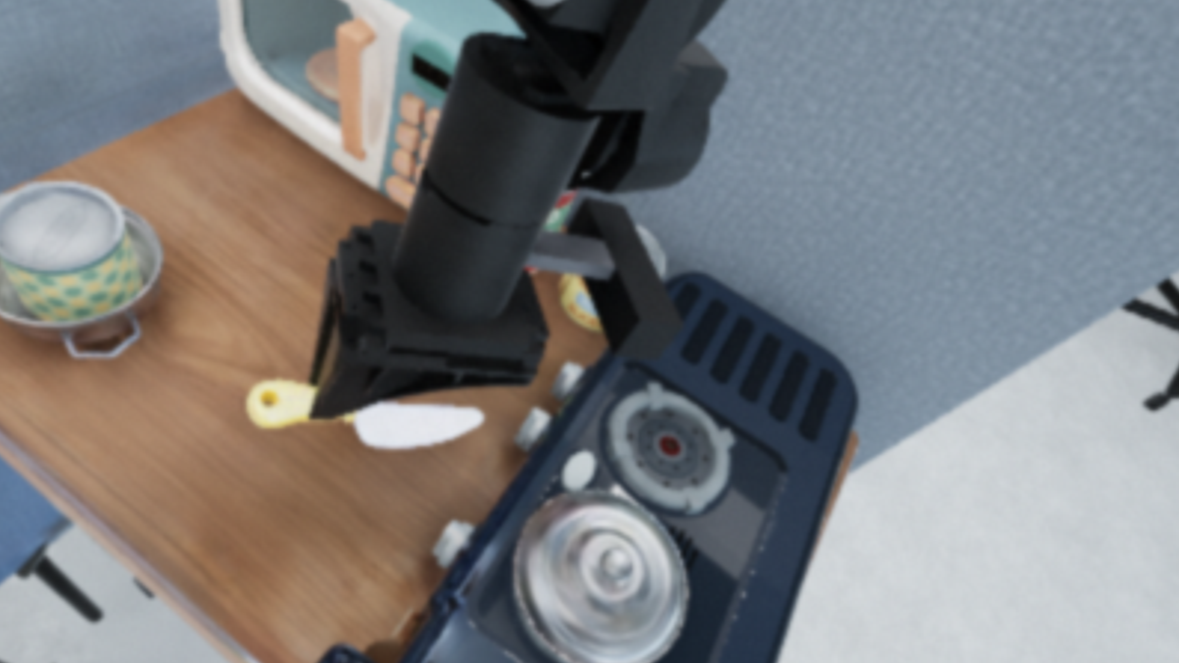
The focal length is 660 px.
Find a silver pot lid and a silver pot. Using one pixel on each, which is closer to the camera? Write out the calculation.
Silver pot lid: pixel (613, 590), depth ~ 32.7 cm
Silver pot: pixel (99, 328), depth ~ 38.5 cm
Comparison: 32.7 < 38.5
Closer to the camera: silver pot lid
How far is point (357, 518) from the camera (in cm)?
38.2
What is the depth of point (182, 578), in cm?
34.2
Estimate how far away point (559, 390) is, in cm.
43.9
